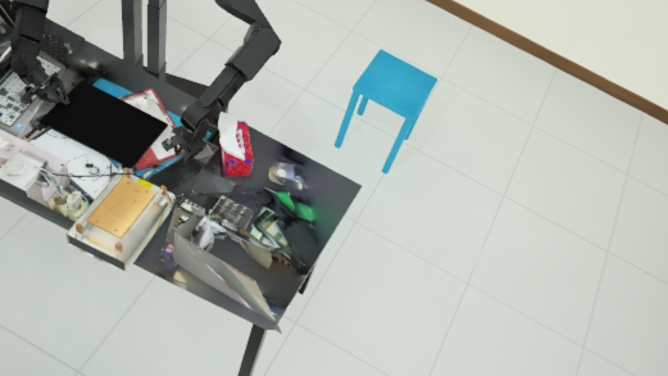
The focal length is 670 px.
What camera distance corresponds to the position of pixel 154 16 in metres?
2.408

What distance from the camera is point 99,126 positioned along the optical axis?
2.244 meters

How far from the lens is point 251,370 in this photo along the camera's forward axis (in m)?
2.450

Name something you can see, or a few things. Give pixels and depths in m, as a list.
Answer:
- screen separator machine [122,199]: 2.021 m
- red tissue box [233,130]: 2.279 m
- black laptop screen [107,123]: 2.258 m

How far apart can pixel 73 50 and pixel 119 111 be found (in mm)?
343

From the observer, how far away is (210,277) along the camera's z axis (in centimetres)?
200.5

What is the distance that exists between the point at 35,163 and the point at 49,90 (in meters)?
0.316

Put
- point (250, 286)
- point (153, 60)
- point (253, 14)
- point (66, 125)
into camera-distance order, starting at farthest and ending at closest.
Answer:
point (153, 60) > point (66, 125) > point (253, 14) > point (250, 286)

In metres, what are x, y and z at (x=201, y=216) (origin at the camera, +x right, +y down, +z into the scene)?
(-0.403, 0.086, 2.050)

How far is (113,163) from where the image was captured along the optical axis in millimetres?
2212

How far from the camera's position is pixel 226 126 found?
2277 mm

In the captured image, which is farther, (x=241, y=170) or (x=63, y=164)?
(x=241, y=170)

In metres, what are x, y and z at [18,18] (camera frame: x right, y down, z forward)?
(-1.026, -0.550, 2.201)

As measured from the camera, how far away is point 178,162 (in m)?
2.261

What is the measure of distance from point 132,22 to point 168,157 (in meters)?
0.562

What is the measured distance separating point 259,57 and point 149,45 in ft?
2.170

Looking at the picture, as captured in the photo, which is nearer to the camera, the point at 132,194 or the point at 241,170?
the point at 132,194

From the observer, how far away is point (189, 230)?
204.9 cm
